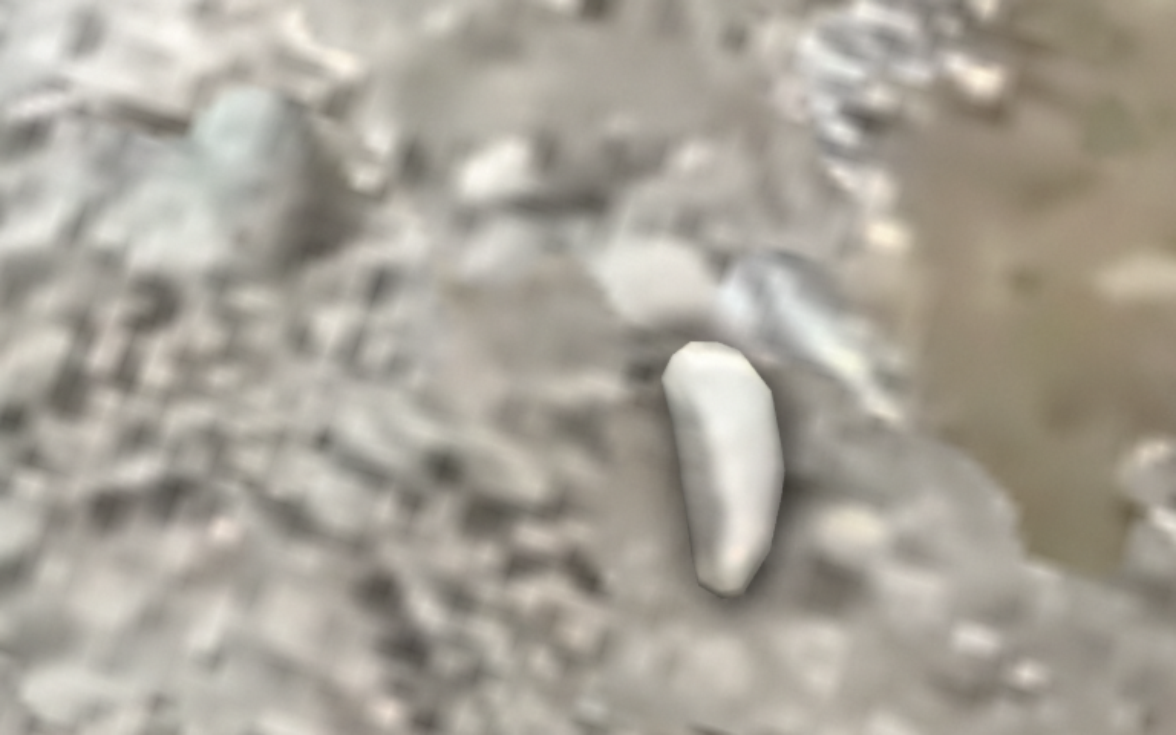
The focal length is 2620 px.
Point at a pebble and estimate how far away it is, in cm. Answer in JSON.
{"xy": [728, 414], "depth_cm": 40.0}
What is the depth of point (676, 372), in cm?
40.5
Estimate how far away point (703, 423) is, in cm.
40.0
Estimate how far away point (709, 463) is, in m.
0.398
